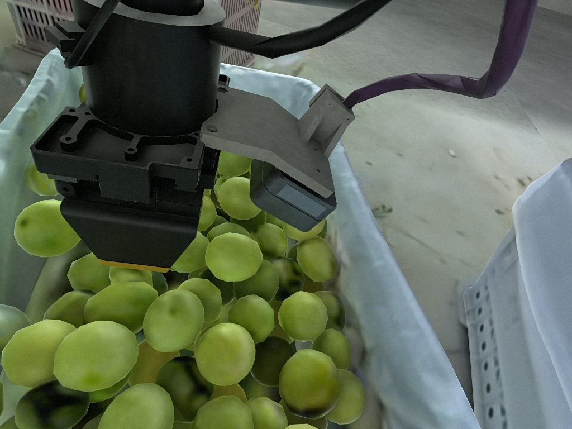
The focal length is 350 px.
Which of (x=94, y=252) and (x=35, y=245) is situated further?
(x=35, y=245)

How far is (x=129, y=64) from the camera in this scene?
126mm

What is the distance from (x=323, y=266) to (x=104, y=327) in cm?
16.1

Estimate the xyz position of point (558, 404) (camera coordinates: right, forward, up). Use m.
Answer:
(0.228, 0.289, -0.159)

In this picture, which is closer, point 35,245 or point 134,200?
point 134,200

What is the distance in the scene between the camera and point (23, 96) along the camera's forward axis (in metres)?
0.282

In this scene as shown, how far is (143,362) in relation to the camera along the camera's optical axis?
21.5 centimetres

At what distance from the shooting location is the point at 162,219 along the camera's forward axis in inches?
6.41

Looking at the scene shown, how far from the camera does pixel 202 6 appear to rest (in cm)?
14.1

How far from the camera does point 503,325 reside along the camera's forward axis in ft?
1.321

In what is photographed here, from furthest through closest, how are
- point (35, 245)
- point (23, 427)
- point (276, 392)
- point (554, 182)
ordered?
1. point (554, 182)
2. point (276, 392)
3. point (35, 245)
4. point (23, 427)

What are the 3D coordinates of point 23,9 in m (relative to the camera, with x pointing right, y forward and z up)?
(-0.572, 0.755, 0.447)

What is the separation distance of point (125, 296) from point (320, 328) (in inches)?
5.17

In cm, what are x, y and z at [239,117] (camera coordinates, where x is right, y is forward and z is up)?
(-2.2, 16.7, 4.7)

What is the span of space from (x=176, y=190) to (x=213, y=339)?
0.091 metres

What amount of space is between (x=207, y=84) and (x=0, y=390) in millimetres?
184

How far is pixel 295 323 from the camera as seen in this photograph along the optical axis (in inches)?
9.50

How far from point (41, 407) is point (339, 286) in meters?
0.203

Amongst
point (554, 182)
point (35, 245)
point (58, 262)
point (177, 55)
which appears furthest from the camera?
point (554, 182)

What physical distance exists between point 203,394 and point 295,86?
34.1cm

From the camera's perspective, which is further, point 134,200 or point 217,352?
point 217,352

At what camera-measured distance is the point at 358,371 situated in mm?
245

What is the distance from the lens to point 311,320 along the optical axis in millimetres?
242
